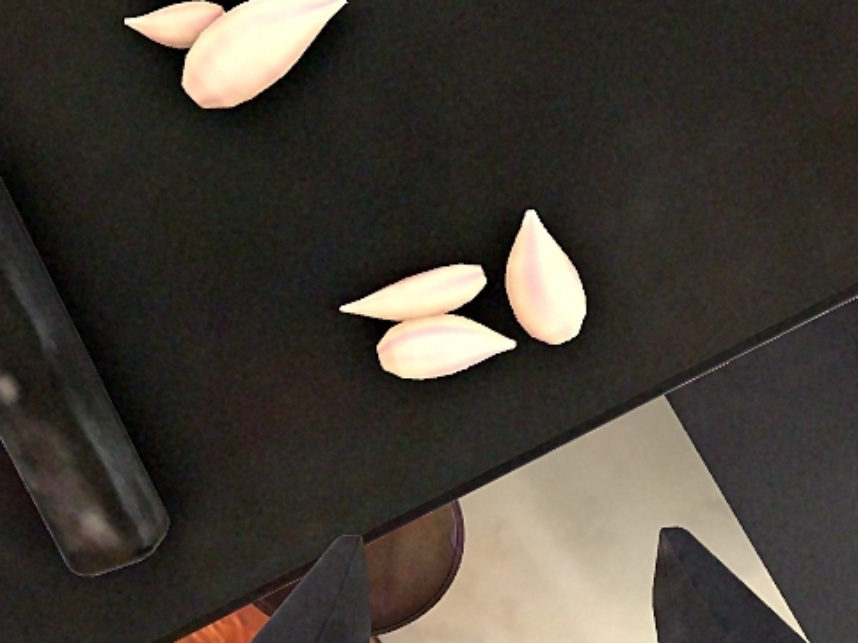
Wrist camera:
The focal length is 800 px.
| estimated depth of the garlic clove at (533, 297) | 0.20 metres |
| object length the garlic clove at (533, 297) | 0.03 metres |
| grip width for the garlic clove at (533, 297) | 0.02 metres |
